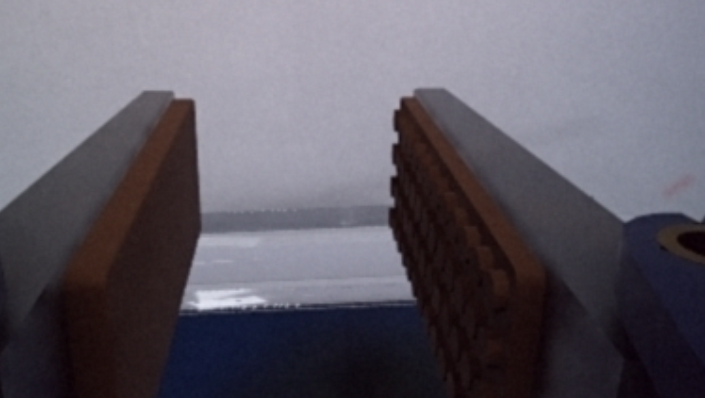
For this image, is the surface at column 25, row 27 less than 0.3 m away from the camera?
Answer:
yes
For this image, determine the depth of the surface at column 474, row 4. In meters, please. Roughly is fine. Number only.
Answer:
0.22
Tell me how far into the scene the surface at column 61, row 100 sits, measured from the camera. In meters, please. Roughly is fine. Number only.
Answer:
0.20
Which of the surface at column 172, row 159 or the surface at column 345, row 112 is the shorter distance from the camera?
Answer:
surface at column 172, row 159
Depth of the surface at column 372, row 19 from the viewer? In meters, please. Roughly is fine. Number only.
Answer:
0.21
